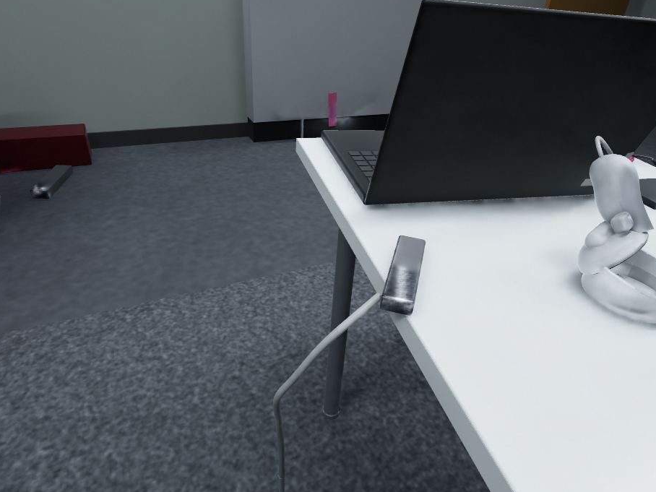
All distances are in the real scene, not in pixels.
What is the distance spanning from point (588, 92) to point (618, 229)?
171mm

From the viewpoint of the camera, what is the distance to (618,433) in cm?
29.1

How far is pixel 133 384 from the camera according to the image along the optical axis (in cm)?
119.5

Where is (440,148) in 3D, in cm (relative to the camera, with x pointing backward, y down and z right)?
(-48.5, -11.0, 12.6)

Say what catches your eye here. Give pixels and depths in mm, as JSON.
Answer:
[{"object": "laptop", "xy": [529, 136], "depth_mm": 499}, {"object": "grey rectangular bar", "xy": [402, 271], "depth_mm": 403}, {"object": "hand controller", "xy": [599, 265], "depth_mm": 391}]

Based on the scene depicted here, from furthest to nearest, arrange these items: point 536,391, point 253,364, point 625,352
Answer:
point 253,364 > point 625,352 > point 536,391

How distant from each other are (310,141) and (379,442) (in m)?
0.764

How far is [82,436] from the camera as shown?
3.495 feet

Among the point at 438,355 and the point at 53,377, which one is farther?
the point at 53,377

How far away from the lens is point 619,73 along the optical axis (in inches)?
17.72

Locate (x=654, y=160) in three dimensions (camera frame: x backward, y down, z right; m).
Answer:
(-0.756, -0.151, 0.580)

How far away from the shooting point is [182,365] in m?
1.256

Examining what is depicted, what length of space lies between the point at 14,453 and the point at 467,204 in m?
1.124

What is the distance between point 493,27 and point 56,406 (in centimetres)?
126.0

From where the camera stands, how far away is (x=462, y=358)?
0.339 meters

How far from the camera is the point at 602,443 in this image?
0.284 metres

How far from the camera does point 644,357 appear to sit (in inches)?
13.90

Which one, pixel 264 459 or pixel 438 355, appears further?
pixel 264 459
